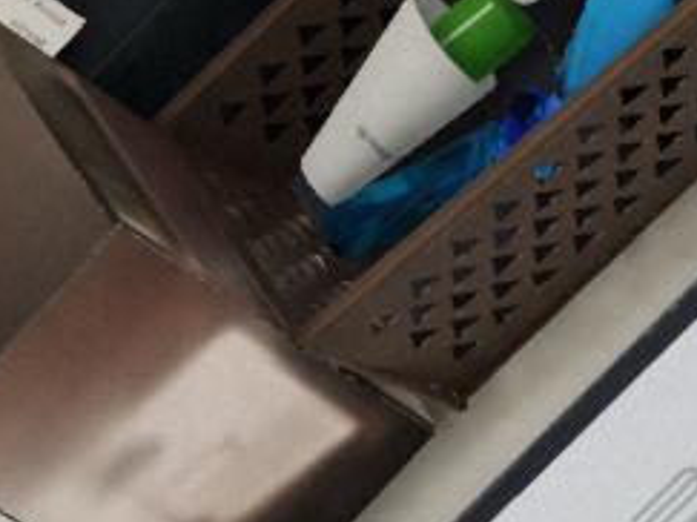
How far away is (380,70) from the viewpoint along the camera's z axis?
6.553ft

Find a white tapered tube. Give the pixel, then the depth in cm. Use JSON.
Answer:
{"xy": [400, 104], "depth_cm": 199.5}

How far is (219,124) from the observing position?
203.4 cm

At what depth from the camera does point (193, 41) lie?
2.02 m

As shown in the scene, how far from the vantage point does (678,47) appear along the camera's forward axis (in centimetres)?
193.8

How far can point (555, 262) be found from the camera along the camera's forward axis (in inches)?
78.22

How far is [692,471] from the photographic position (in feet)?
6.35

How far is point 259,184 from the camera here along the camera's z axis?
2.05m

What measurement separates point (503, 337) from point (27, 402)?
152 millimetres

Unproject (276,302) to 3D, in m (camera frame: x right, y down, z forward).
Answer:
(-0.020, 0.012, 1.968)

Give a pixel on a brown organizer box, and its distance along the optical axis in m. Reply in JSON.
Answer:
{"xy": [207, 471], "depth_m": 1.976}

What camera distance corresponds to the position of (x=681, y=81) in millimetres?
1975

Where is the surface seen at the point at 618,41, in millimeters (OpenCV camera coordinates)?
(74, -60, 1957)
